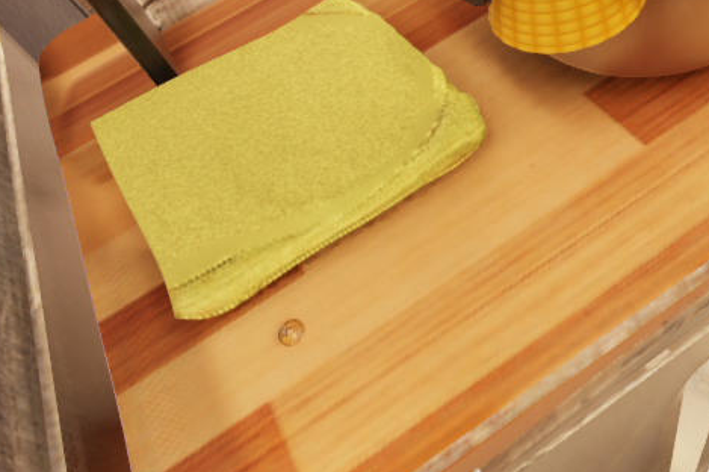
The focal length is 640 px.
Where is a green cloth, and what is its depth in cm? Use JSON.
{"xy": [316, 127], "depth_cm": 22.2}
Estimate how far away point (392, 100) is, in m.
0.22
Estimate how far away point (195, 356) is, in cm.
19.0
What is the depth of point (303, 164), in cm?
21.3
